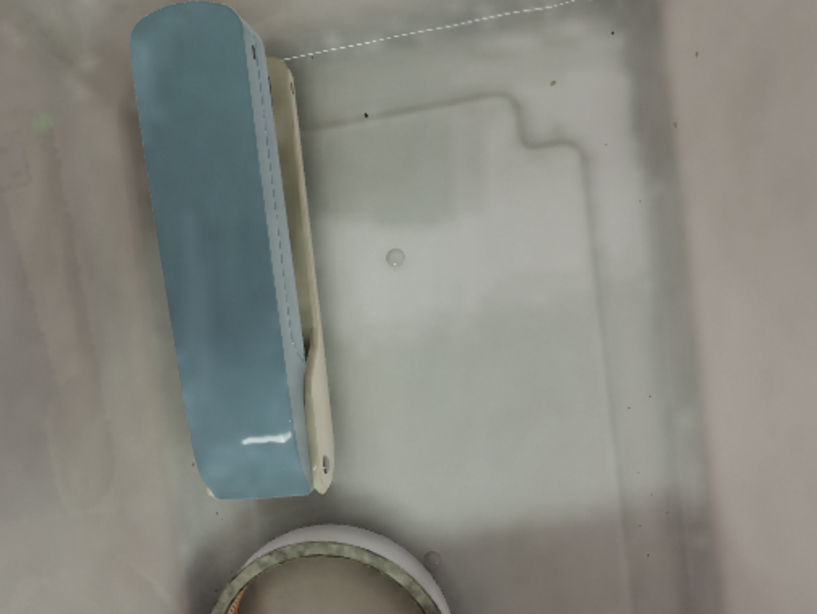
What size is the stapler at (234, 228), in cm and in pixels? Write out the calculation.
Real span ≈ 14.0 cm
Opposite edges: (202, 1), (273, 497)
Span in the image = sqrt((273 - 202)^2 + (497 - 1)^2) = 501 px
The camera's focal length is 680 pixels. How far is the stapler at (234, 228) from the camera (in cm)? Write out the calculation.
Distance from the camera = focal length * real span / span in the image = 680 * 14.0 / 501 = 19.0 cm
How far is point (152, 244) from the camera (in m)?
0.259
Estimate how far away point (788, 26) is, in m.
0.158
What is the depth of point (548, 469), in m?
0.243
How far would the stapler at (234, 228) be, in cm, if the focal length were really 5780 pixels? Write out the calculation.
Distance from the camera = focal length * real span / span in the image = 5780 * 14.0 / 501 = 161.5 cm
